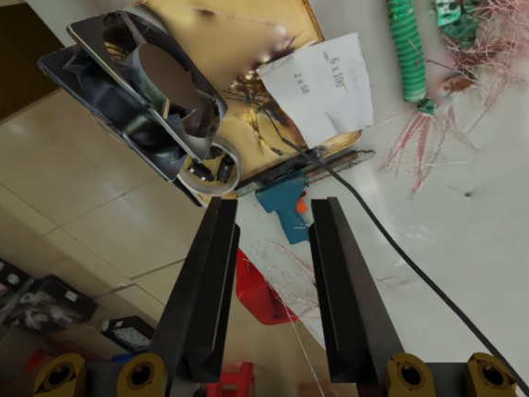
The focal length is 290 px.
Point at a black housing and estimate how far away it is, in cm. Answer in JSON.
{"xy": [203, 171], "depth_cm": 36.9}
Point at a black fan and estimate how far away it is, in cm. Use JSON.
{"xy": [152, 99], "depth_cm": 22.8}
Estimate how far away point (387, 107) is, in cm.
38.4
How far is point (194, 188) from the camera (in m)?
0.377
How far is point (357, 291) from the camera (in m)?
0.090
